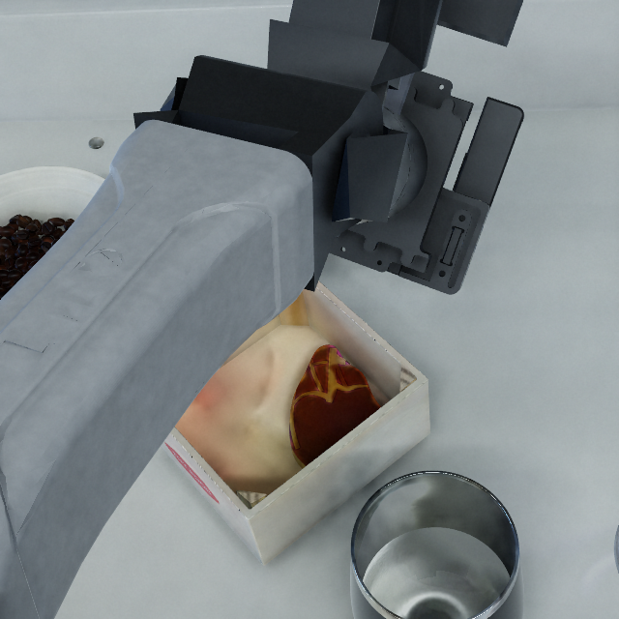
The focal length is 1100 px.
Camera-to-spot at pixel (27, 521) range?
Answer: approx. 10.0in
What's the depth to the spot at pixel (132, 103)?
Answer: approx. 33.9in
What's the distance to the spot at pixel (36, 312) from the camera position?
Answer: approx. 11.6in
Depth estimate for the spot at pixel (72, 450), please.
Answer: approx. 10.7in
